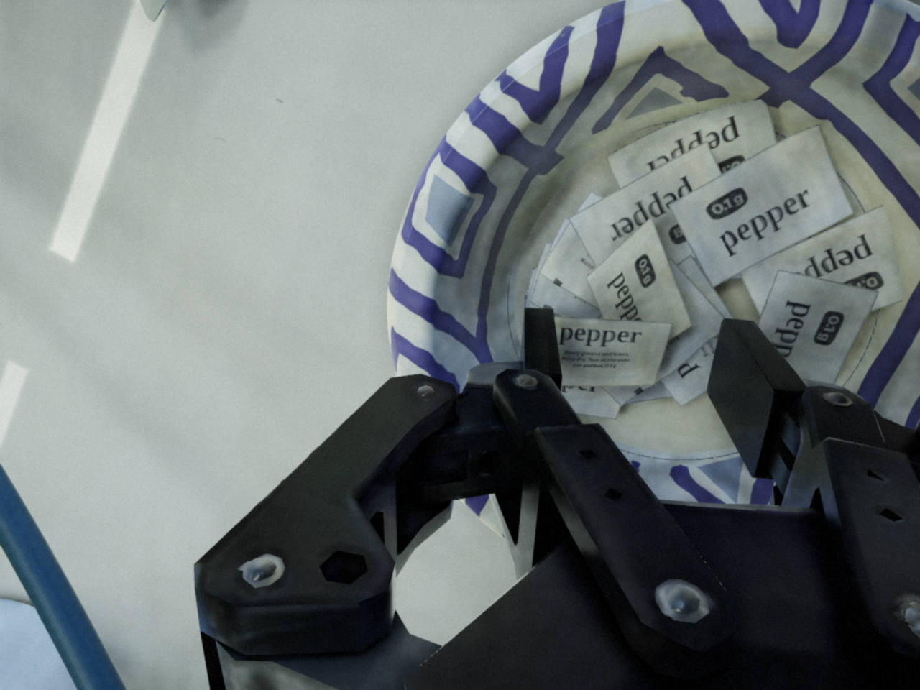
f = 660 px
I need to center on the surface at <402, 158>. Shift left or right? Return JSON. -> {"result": "left"}
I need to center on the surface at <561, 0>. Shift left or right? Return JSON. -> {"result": "left"}
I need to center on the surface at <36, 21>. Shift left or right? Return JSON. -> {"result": "left"}
